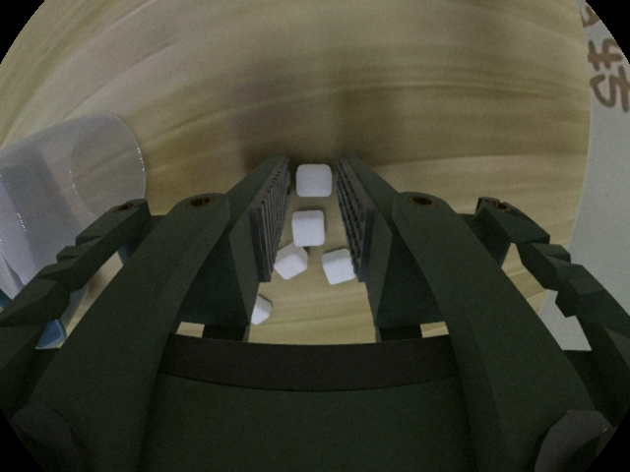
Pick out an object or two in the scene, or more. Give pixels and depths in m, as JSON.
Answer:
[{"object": "white sugar cube", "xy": [315, 181], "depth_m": 0.108}]

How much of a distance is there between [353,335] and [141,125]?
0.21m

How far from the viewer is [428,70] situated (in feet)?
0.31

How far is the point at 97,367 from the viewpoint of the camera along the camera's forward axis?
1.2 centimetres

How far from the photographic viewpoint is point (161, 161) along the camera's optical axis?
117 millimetres

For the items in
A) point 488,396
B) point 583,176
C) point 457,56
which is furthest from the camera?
point 583,176

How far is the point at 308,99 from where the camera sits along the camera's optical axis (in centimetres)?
10.4

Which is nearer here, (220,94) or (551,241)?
(220,94)

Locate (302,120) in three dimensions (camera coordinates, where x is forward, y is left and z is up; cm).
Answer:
(10.9, 0.6, 5.5)

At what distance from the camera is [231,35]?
8.7cm

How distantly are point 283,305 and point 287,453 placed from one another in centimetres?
15.9

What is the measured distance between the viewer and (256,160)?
0.390 ft

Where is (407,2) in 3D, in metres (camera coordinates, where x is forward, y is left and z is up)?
(0.076, -0.045, 0.115)

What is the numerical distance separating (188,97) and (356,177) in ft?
0.32

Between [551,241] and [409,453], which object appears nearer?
[409,453]

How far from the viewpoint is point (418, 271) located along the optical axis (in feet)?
0.14

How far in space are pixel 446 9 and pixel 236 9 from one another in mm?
105

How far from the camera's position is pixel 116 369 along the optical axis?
0.042 feet
